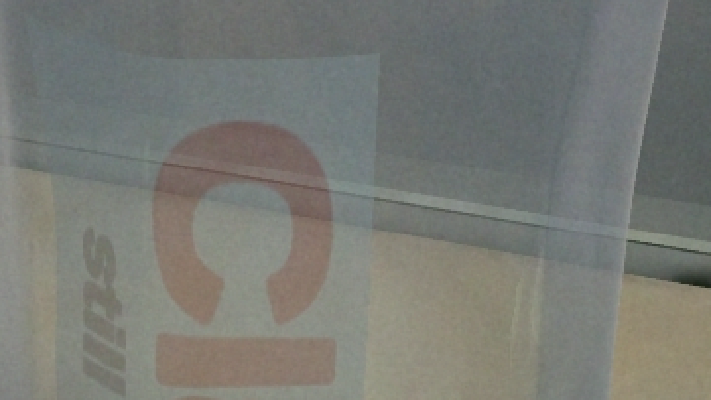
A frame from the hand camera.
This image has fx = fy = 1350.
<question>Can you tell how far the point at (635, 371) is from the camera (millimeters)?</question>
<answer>176</answer>
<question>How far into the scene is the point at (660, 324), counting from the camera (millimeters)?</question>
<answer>183</answer>
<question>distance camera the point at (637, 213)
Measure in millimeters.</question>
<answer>256</answer>
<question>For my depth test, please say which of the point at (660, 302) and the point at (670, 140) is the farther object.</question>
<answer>point at (670, 140)</answer>
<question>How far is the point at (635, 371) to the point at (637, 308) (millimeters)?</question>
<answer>12</answer>
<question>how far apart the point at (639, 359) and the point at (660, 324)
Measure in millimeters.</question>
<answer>8</answer>
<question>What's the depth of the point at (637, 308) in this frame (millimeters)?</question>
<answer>186</answer>
